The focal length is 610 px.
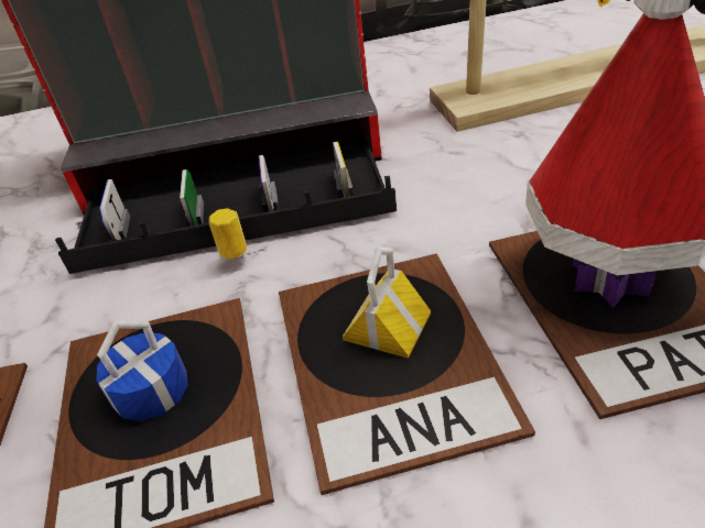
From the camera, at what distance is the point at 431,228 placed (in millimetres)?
466

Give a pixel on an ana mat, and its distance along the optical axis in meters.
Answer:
[358,404], 0.345 meters

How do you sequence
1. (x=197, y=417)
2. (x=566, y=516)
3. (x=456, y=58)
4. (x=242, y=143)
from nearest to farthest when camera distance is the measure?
(x=566, y=516) → (x=197, y=417) → (x=242, y=143) → (x=456, y=58)

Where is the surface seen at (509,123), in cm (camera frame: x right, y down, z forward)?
(14.8, -13.2, 57.3)

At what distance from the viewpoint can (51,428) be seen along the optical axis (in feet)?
1.188

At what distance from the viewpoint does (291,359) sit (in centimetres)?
38.2

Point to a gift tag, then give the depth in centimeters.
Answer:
[345, 180], 47.6 centimeters

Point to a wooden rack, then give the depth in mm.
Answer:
(567, 84), 586 mm

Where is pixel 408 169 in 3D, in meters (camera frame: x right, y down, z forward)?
(0.049, -0.082, 0.532)

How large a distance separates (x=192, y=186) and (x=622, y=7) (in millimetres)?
594

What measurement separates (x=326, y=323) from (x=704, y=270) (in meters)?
0.250

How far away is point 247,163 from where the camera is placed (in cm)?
56.4

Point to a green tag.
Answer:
[188, 186]

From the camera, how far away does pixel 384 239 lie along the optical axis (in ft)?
1.517

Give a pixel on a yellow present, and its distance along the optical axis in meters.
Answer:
(392,322), 0.361 meters

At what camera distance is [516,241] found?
436mm

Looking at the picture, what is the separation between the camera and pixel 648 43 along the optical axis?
0.292 metres

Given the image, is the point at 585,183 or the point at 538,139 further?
the point at 538,139

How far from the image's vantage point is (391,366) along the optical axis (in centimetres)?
36.2

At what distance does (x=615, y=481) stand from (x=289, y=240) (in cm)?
28.0

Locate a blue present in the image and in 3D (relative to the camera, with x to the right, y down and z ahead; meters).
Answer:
(134,387), at (-0.121, 0.069, 0.339)

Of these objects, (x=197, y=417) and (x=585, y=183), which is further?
(x=197, y=417)

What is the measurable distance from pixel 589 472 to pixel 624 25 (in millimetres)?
598
